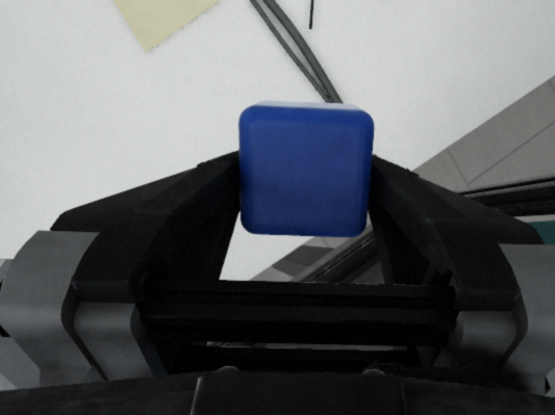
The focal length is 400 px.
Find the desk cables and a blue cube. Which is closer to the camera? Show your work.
Desk cables: at (296, 37), depth ≈ 37.8 cm
Blue cube: at (301, 148), depth ≈ 13.2 cm
Comparison: 13.2 < 37.8
Answer: blue cube
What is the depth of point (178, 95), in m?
0.352
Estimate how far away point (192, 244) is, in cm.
13.3
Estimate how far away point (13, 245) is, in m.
0.309
